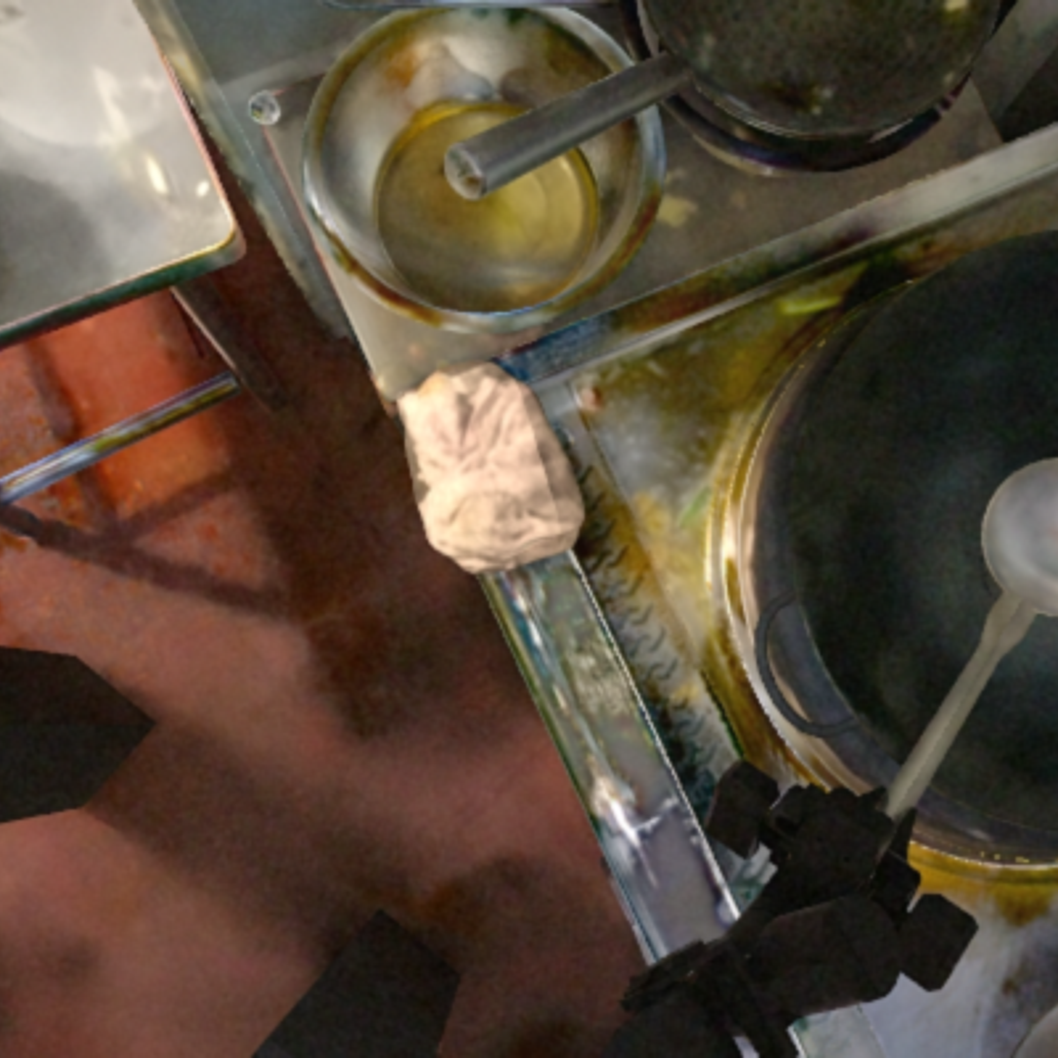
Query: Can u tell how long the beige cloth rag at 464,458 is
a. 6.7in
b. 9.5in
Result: a
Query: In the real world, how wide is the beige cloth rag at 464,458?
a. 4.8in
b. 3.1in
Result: a
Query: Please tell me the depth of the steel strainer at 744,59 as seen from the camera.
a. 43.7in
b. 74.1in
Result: a
